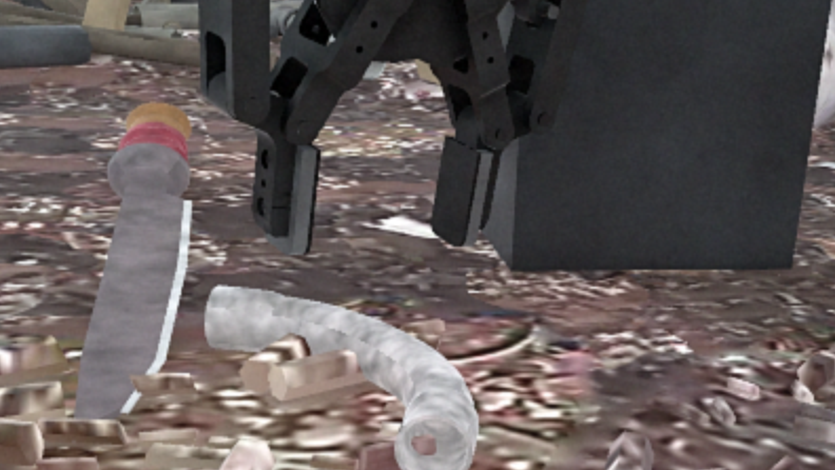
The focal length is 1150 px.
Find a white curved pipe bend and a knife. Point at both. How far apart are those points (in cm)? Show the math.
White curved pipe bend: pixel (420, 384), depth ≈ 35.0 cm
Knife: pixel (142, 230), depth ≈ 49.9 cm
Difference in the image plane ≈ 15.6 cm
Depth difference = 49.9 - 35.0 = 14.9 cm
Total distance = √(difference in the image plane² + depth difference²) = √(15.6² + 14.9²) = 21.6 cm
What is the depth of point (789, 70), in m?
0.52
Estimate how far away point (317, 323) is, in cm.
39.7
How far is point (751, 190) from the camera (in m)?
0.54
